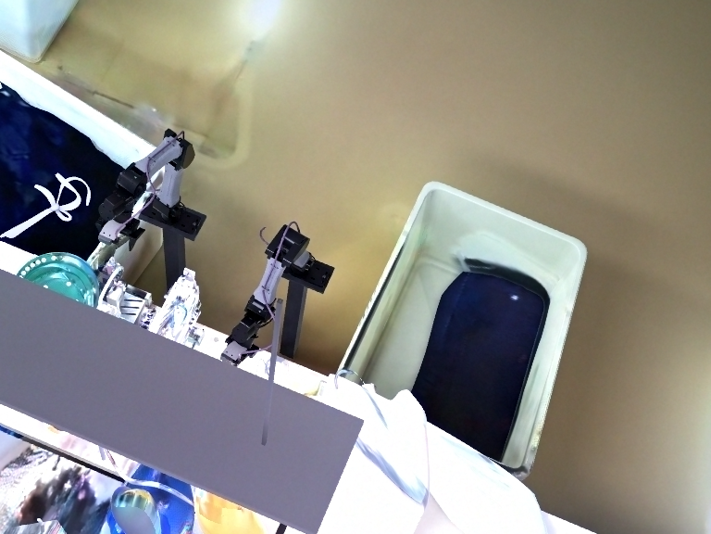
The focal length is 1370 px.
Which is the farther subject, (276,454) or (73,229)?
(73,229)

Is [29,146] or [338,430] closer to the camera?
[338,430]

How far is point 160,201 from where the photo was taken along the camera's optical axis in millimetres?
4526

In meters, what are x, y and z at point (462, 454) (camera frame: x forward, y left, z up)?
(4.371, -0.342, -0.600)

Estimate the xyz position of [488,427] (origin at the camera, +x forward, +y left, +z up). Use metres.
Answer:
(5.248, -0.511, -0.617)

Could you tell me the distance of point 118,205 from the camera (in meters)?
4.146

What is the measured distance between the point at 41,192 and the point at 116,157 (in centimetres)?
31.7

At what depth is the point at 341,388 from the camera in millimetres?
4206

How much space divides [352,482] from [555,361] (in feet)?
3.312

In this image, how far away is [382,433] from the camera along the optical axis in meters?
4.189

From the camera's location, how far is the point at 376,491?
419.2 centimetres

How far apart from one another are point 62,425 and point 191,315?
1.568 metres

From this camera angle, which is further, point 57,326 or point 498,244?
point 498,244

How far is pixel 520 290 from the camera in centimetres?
544.1

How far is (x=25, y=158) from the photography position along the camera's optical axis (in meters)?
5.075

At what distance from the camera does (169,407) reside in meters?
2.791

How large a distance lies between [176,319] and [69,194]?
3.408ft
